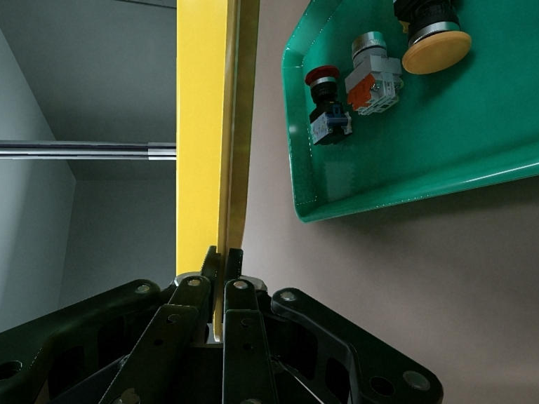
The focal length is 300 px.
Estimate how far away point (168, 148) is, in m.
0.957
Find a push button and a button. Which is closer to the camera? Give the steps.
Push button: at (322, 120), depth ~ 31.3 cm
Button: at (430, 36), depth ~ 18.5 cm
Compare the depths: 18.5 < 31.3
Closer to the camera: button
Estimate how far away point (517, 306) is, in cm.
17.1
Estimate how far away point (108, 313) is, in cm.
9.6
